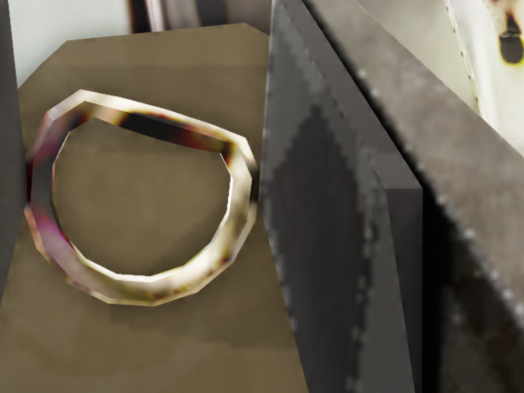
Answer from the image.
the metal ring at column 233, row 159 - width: 2.5 centimeters
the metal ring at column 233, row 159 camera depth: 8.2 centimeters
